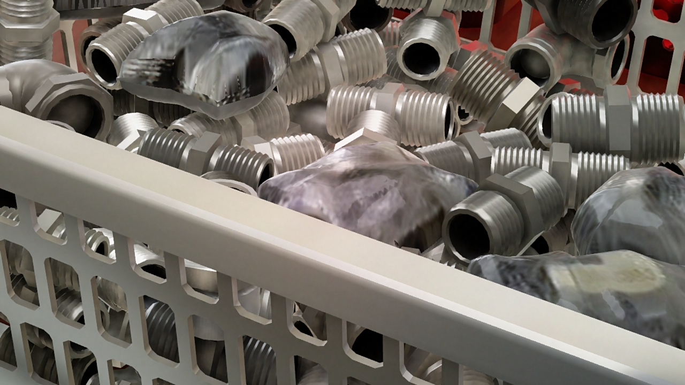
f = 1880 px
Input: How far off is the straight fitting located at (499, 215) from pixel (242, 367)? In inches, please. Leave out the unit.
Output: 3.7
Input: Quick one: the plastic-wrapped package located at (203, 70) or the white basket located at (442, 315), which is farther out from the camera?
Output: plastic-wrapped package
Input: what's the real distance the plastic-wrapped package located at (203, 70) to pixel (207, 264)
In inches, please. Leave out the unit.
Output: 6.9
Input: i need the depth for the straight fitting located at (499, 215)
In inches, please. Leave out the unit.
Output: 21.4
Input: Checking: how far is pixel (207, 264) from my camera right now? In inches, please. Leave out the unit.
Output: 17.8
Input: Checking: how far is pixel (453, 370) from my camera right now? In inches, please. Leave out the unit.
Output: 17.8
